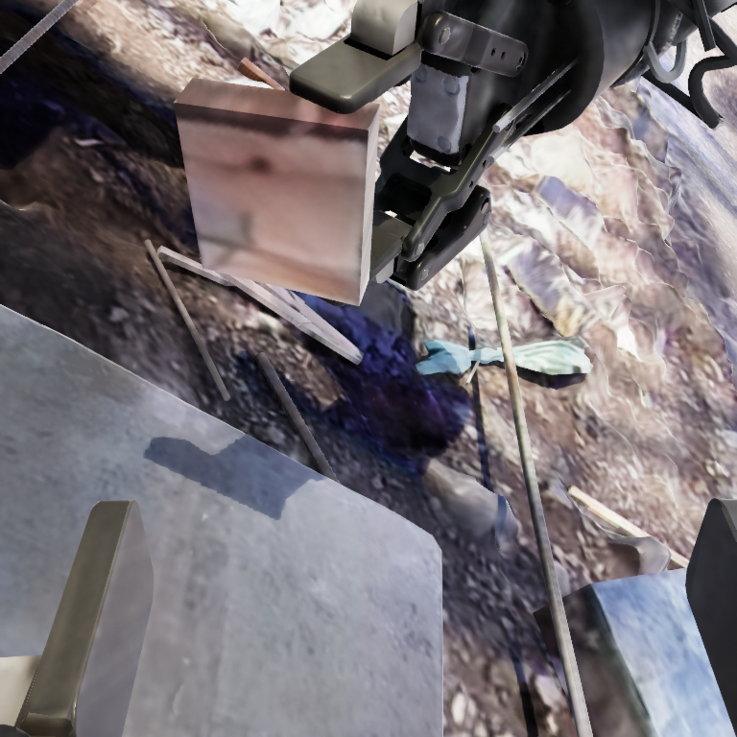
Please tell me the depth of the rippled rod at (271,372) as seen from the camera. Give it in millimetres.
660 mm
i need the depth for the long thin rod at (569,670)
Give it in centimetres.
55.6 cm
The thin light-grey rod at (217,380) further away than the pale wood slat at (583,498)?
nope
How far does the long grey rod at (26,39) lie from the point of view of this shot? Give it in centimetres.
68.5 cm
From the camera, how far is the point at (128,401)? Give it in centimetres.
40.6 cm
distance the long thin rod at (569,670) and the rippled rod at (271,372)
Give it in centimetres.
29.3 cm
